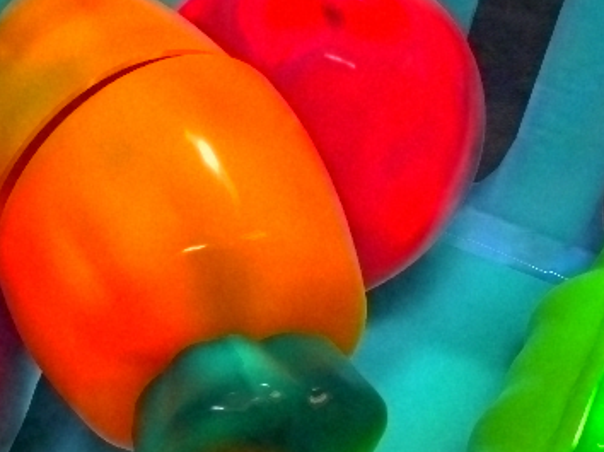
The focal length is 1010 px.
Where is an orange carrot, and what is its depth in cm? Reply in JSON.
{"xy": [203, 302], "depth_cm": 8.7}
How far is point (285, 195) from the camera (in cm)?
9.1
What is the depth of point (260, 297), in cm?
8.9
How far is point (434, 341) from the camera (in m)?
0.162
